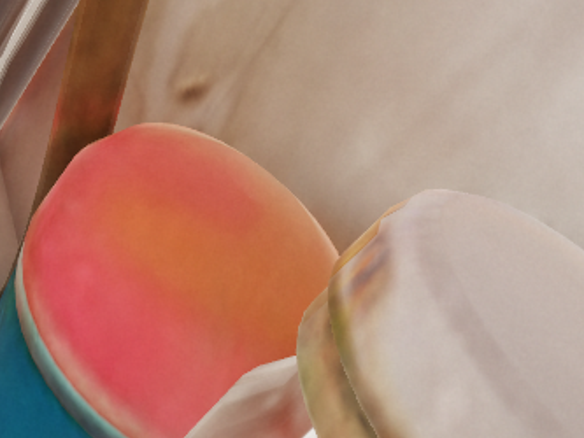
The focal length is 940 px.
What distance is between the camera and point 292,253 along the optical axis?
0.195 metres

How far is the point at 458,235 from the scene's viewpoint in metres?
0.125

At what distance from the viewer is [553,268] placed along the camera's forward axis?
13.9 centimetres

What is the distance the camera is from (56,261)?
0.178 metres

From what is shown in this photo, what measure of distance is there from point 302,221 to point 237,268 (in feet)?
0.105

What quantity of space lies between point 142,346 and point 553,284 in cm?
7.3

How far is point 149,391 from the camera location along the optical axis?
0.559ft

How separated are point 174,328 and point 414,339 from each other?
0.231 feet

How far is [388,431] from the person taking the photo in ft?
0.358

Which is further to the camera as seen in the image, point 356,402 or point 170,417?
point 170,417

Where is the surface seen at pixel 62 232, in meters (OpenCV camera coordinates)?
(-0.044, 0.003, 0.180)

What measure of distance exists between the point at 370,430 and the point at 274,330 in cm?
6.8

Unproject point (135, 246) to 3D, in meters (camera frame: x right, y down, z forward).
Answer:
(-0.029, 0.005, 0.174)

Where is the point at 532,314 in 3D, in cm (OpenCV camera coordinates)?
(2.9, 1.1, 12.1)

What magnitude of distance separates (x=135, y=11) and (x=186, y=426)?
0.093 metres

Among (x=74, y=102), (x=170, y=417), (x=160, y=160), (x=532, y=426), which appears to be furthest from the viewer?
(x=74, y=102)

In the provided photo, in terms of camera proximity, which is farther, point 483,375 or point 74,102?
point 74,102

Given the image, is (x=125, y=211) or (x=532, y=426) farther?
(x=125, y=211)

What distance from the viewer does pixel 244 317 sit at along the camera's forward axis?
0.578 feet

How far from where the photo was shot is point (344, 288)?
0.404ft

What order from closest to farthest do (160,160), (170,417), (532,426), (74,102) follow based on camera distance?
1. (532,426)
2. (170,417)
3. (160,160)
4. (74,102)

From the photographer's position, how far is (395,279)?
116 millimetres

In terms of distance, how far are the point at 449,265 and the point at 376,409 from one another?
0.063 feet
